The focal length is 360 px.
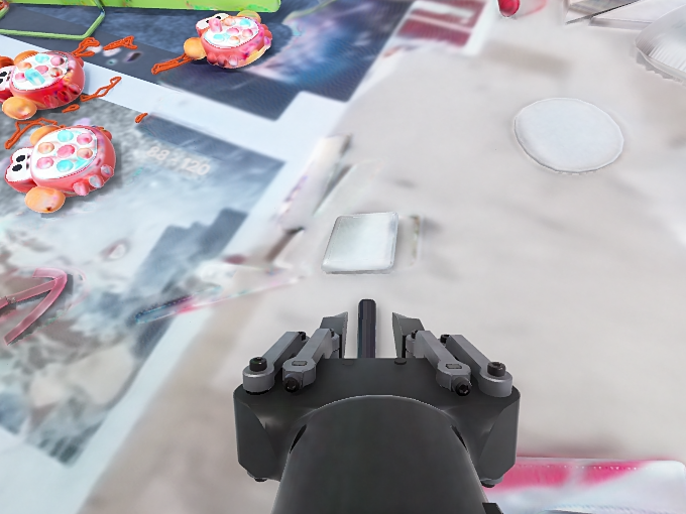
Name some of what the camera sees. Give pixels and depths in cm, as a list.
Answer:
- white oval lid (547,137): 39.9 cm
- white slab (344,250): 32.6 cm

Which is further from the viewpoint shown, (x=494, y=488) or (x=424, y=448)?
(x=494, y=488)

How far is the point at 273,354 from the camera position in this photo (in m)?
0.13

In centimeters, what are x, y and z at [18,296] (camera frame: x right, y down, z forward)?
(-28.1, 3.7, 32.7)

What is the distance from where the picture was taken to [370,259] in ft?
1.05

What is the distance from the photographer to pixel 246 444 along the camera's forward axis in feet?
0.37

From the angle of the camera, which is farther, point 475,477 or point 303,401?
point 303,401

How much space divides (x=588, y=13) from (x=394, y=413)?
67.1 cm

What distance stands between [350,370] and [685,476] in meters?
0.28

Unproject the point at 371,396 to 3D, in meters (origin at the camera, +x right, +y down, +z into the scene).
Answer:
(0.008, 0.035, 0.089)

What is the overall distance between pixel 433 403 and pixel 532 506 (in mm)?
197

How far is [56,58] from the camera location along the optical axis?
45.1 cm

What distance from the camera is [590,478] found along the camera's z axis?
233mm

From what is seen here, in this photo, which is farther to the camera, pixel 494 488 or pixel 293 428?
pixel 494 488

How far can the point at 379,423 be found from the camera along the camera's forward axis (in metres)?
0.08

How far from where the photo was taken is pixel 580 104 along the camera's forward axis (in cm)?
42.4

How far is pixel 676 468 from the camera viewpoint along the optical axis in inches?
9.18

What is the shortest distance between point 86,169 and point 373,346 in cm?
33.0
